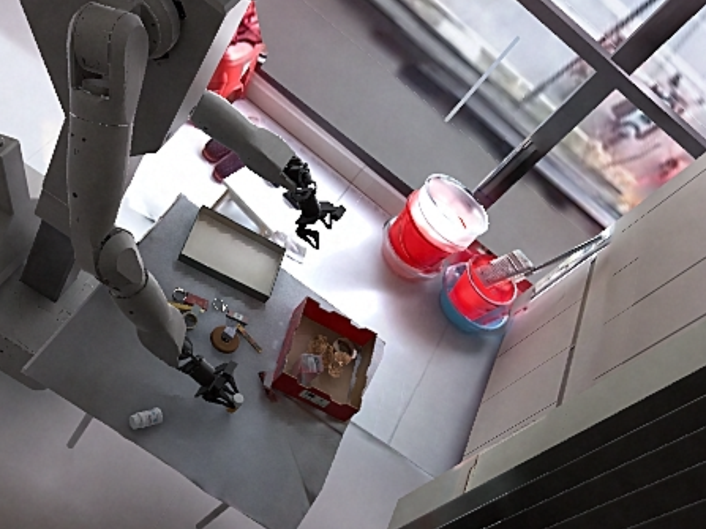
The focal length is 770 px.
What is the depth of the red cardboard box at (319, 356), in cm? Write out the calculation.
Physical span ≈ 27.6 cm
Edge pixels: (284, 339), (366, 378)
Span in the image = √((366 − 284)² + (378 − 339)²) = 91 px
Depth = focal length × physical span ÷ span in the image = 770 × 27.6 ÷ 91 = 233.5 cm
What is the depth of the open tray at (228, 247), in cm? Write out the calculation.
Physical span ≈ 29.8 cm
Edge pixels: (189, 231), (277, 275)
Span in the image = √((277 − 189)² + (275 − 231)²) = 98 px
Depth = focal length × physical span ÷ span in the image = 770 × 29.8 ÷ 98 = 234.1 cm
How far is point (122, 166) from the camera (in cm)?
150.2
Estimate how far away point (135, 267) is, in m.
1.650
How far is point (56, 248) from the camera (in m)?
2.154
